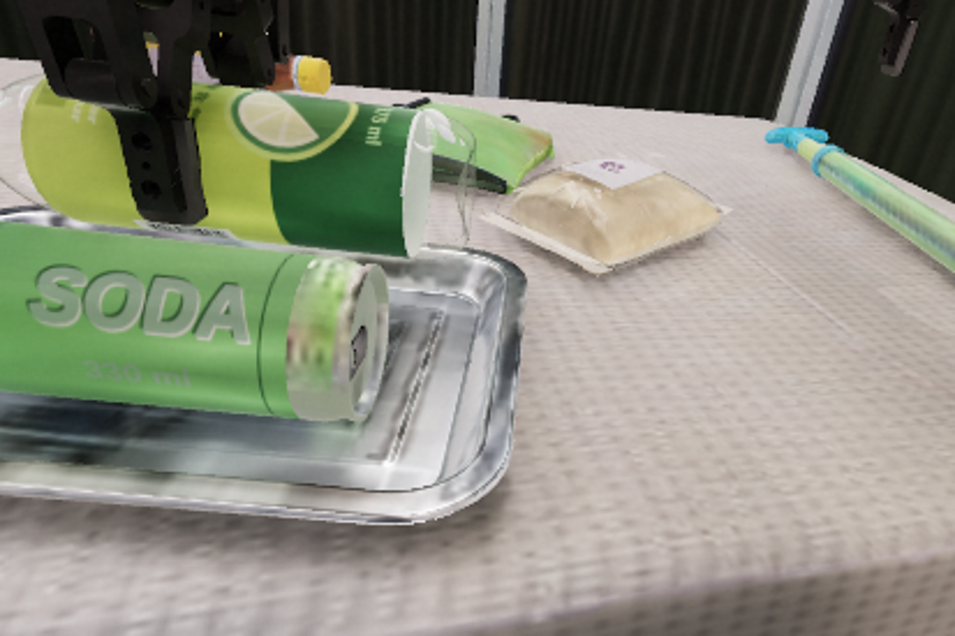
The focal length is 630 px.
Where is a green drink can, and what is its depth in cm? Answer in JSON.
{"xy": [292, 366], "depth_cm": 18.7}
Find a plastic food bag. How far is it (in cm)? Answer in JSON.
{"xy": [588, 232], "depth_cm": 35.2}
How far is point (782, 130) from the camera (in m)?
0.720
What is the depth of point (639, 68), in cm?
110.7
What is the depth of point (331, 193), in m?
0.228
